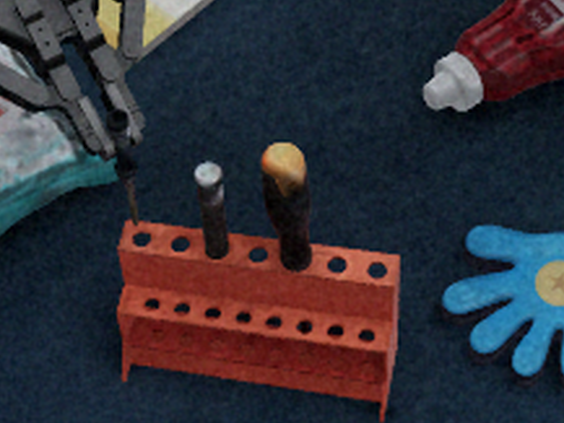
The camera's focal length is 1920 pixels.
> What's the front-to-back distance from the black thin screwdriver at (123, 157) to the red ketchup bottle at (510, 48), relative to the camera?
0.24 m
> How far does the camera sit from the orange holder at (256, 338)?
1.26 m
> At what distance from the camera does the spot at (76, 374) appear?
1.28 m
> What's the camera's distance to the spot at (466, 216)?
1.34 m
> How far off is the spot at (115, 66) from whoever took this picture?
1.13 m
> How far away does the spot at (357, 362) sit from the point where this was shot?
1.24 m
